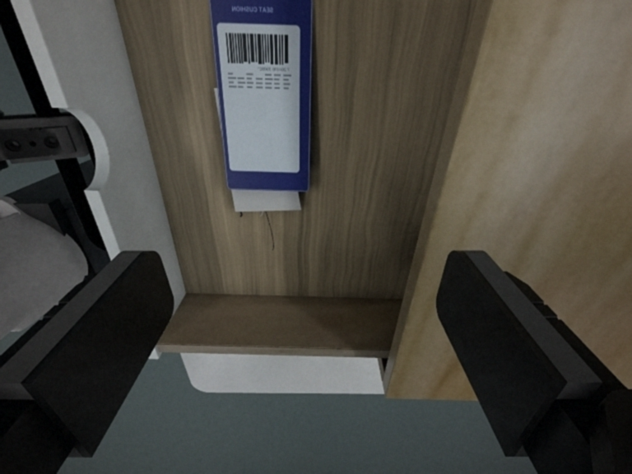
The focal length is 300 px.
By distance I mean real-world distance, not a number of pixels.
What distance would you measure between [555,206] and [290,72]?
0.505 ft

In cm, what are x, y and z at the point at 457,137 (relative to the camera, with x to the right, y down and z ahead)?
(5.8, -4.0, 12.0)

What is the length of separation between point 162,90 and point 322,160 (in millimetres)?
109

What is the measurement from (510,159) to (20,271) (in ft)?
1.696

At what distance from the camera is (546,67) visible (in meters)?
0.107

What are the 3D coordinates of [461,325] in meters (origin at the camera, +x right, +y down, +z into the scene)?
(0.034, 0.021, 0.069)

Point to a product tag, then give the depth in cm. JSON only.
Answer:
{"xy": [266, 44], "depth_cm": 16.7}

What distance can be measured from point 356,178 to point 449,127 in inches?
3.56

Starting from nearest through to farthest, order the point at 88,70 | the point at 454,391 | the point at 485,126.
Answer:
the point at 485,126, the point at 88,70, the point at 454,391

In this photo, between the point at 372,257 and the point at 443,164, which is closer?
the point at 443,164

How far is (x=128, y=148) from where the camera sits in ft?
0.587

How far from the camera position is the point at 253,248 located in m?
0.243

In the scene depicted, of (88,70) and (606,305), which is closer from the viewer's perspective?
(88,70)

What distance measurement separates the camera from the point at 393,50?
0.563 feet

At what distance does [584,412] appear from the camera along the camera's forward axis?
42mm

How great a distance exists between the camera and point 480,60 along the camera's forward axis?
0.349ft

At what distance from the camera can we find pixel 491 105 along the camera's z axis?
4.49 inches

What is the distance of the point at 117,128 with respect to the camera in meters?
0.168
